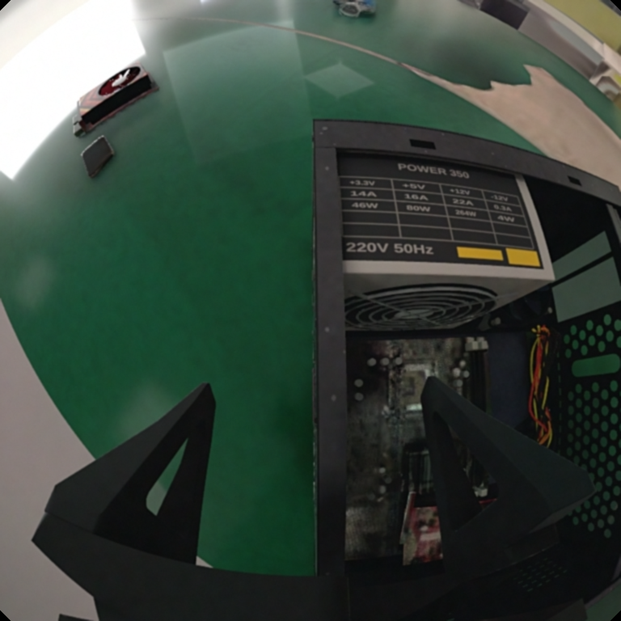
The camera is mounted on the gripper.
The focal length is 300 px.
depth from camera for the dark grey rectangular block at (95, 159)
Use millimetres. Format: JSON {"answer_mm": 351}
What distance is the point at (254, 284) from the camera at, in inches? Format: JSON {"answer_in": 12.1}
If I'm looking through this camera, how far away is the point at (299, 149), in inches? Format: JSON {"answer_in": 13.9}
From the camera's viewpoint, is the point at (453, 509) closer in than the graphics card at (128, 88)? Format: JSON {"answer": true}
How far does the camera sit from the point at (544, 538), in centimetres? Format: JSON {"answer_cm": 4.6}
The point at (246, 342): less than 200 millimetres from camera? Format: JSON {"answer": false}
